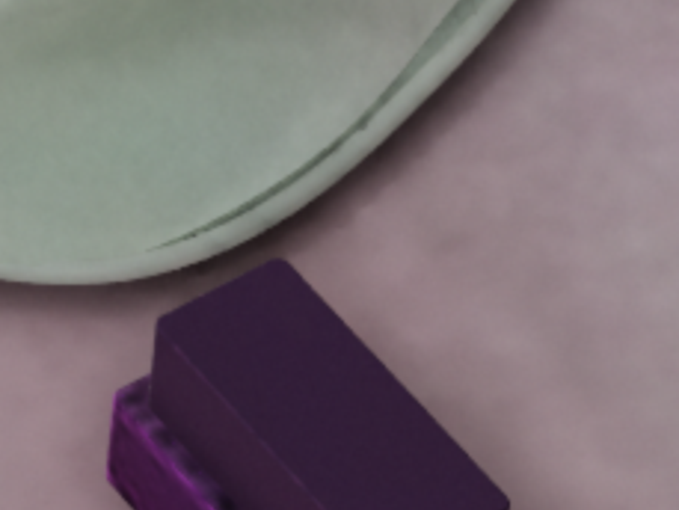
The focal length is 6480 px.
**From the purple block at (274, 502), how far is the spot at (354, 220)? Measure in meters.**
0.087

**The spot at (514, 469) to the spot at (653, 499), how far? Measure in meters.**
0.022

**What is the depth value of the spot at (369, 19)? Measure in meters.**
1.026

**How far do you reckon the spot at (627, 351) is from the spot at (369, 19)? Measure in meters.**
0.071

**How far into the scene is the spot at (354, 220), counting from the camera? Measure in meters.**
1.013

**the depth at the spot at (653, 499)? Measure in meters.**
0.981

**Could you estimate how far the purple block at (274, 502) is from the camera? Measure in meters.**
0.937

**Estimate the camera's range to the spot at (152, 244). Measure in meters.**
0.997

